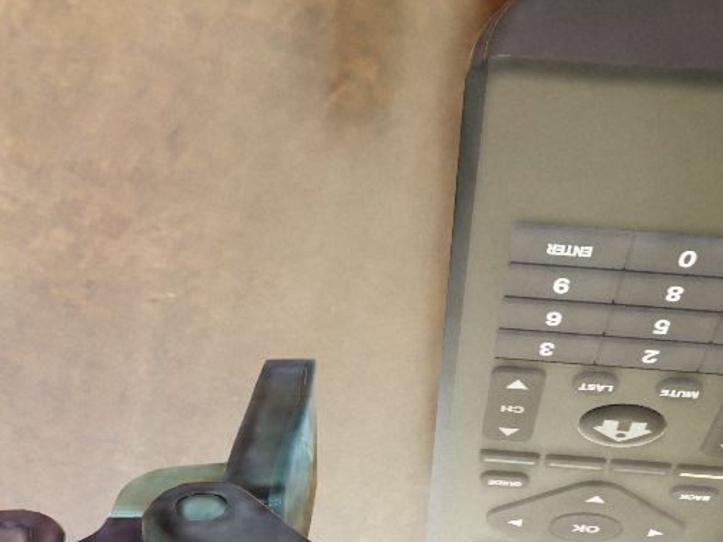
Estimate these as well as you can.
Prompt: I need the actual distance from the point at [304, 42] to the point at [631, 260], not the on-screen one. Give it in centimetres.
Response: 5.0

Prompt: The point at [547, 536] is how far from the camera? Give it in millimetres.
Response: 203

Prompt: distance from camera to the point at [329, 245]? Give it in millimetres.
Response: 177

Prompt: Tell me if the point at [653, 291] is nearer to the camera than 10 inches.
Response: Yes

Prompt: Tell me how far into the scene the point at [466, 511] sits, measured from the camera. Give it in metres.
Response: 0.199

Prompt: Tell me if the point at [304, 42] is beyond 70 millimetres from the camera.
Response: Yes

